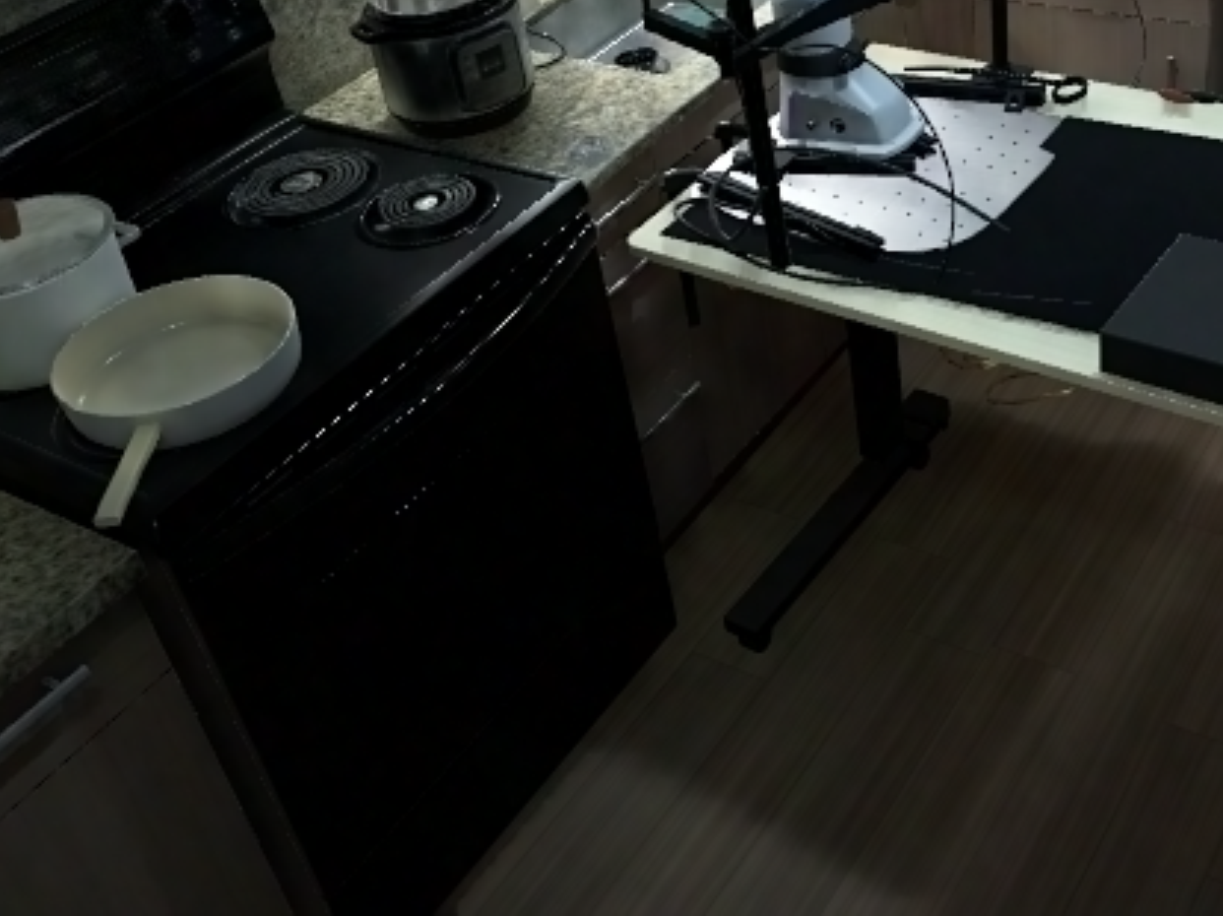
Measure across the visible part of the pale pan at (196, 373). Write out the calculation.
Actual size ≈ 28.1 cm
Edges: (86, 435), (274, 286)
Apparent size = √((274 - 86)² + (435 - 286)²) = 240 px
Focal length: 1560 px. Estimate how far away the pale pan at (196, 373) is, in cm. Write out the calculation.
Depth = focal length × actual size / apparent size = 1560 × 28.1 / 240 = 182.7 cm
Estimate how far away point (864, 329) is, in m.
2.67
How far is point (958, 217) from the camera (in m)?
2.12
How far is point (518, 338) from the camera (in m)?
2.09
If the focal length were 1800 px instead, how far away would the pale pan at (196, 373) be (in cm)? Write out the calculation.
Depth = focal length × actual size / apparent size = 1800 × 28.1 / 240 = 210.8 cm
